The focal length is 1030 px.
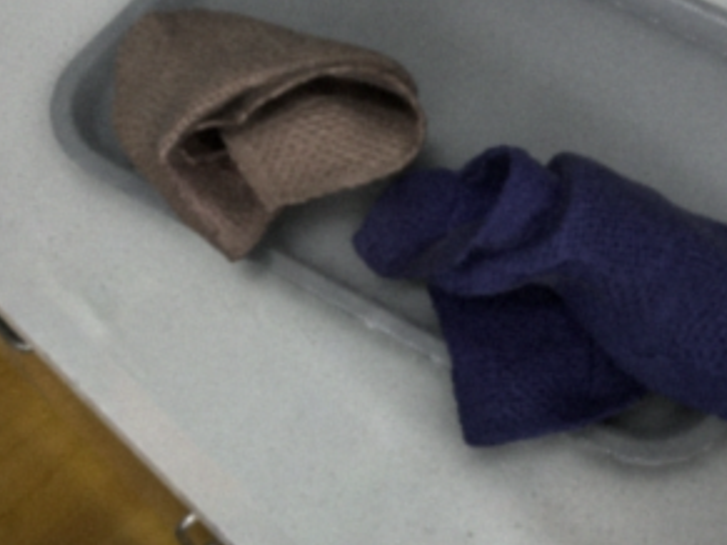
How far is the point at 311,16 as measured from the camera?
643 mm

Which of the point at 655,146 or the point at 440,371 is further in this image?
the point at 655,146

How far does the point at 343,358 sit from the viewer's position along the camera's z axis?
0.538m

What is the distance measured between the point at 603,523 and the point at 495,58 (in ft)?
0.946

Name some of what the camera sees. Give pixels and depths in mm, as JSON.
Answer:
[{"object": "brown towel", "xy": [293, 138], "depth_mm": 529}, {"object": "blue towel", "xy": [623, 286], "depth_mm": 479}]

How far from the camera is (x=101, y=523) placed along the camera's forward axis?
53.19 inches

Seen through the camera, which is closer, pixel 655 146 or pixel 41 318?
pixel 41 318

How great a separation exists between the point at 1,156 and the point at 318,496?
10.39 inches

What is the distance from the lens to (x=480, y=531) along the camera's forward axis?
1.628ft

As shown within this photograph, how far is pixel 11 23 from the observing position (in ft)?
2.100

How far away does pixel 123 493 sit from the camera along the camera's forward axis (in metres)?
1.369

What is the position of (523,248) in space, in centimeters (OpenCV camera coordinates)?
(7.6, -1.1, 48.1)

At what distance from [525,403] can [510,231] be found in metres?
0.086

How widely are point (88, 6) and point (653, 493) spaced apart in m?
0.438

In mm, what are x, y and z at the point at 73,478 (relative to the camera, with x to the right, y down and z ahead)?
(-366, 262, 1378)

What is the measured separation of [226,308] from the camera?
0.551 meters

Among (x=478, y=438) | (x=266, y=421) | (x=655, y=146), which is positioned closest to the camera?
(x=478, y=438)

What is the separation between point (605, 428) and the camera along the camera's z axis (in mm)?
502
